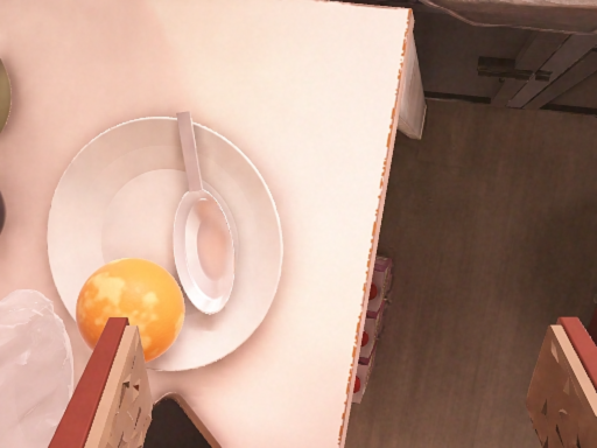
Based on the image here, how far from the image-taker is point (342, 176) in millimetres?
448

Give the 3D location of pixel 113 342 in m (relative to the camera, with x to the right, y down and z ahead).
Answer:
(-0.033, 0.021, 0.108)

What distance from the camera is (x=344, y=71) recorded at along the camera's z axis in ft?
1.45

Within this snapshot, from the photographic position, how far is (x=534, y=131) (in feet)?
3.89

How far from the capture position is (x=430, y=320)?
4.144ft

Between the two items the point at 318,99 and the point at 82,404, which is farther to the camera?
the point at 318,99

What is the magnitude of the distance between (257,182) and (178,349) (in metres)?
0.14

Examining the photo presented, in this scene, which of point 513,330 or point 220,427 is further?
point 513,330

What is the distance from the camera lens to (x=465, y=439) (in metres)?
1.27

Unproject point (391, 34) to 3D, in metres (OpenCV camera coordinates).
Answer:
(0.065, -0.133, 0.431)

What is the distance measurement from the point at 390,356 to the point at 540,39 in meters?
0.88

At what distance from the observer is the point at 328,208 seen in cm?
45.2

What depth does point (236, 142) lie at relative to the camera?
0.47 metres

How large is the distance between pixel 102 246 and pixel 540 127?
3.126ft

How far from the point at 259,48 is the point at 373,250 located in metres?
0.17

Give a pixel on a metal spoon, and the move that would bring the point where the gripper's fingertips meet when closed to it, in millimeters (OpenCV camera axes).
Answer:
(211, 253), offset (-75, -5, 349)

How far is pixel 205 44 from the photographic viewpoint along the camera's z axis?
464mm

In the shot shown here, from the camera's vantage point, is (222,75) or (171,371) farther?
(171,371)
